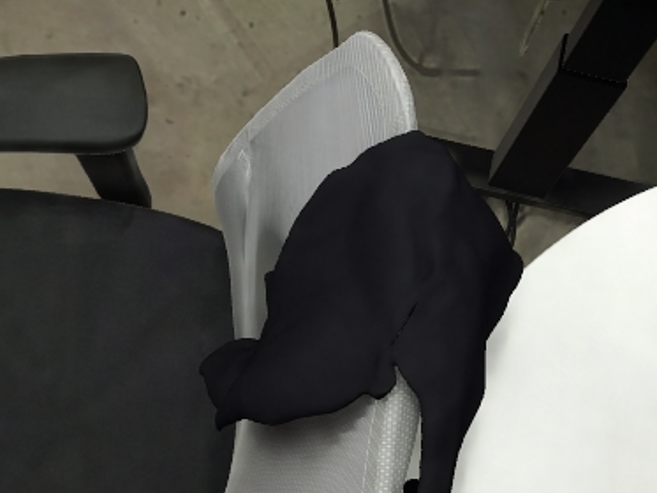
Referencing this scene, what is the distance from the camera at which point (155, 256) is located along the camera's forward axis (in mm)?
1438

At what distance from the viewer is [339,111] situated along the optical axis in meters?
0.963

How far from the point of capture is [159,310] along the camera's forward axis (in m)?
1.429

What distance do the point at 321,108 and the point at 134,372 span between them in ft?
1.722

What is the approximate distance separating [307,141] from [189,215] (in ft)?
2.958

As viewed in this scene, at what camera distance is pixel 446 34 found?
6.648 ft

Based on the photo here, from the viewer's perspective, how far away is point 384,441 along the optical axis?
2.693ft

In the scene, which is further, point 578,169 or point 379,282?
point 578,169

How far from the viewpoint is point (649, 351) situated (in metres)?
1.155

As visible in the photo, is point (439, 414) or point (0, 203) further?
point (0, 203)

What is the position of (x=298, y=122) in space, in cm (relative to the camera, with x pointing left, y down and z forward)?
(2.3, -9.5, 102.1)

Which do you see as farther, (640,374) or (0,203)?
(0,203)

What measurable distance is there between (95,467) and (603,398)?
1.781 ft

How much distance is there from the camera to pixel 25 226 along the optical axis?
1426mm

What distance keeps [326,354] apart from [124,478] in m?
0.585

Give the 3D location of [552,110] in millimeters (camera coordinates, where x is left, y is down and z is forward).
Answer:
(-274, -167, 1634)

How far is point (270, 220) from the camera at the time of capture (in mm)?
1100
